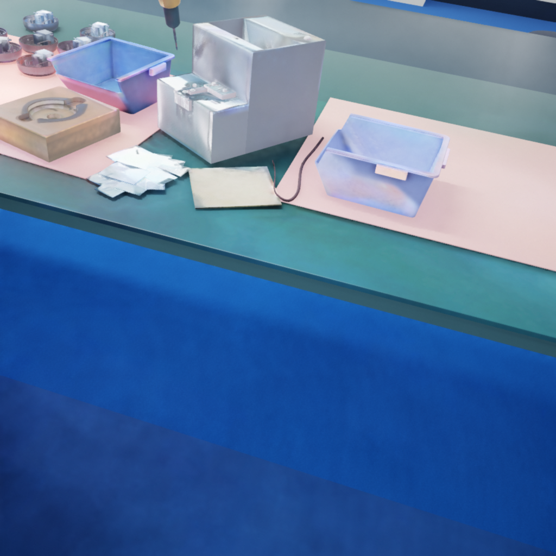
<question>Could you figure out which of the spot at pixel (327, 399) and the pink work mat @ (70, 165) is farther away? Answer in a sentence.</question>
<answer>The farther one is the spot at pixel (327, 399).</answer>
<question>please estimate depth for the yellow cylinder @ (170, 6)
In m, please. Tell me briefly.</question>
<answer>Maybe 0.763m.</answer>
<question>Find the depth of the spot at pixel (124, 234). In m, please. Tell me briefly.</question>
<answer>Depth: 0.692m.</answer>
